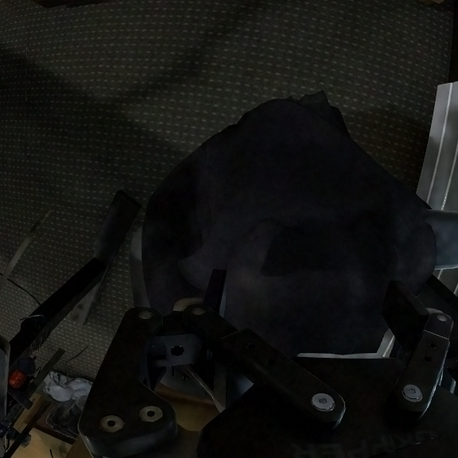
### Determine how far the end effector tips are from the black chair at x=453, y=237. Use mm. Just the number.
156

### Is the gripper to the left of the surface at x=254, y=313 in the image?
no

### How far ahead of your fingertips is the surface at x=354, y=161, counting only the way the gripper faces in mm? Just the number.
70

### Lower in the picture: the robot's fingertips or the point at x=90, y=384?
the point at x=90, y=384

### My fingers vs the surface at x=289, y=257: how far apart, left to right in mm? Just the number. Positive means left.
6

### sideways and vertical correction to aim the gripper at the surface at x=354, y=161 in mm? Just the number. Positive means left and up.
-45, 62

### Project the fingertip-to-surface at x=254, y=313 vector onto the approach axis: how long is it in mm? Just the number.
10

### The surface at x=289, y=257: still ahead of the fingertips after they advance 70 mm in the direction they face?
no

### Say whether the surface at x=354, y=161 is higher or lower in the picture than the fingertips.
higher

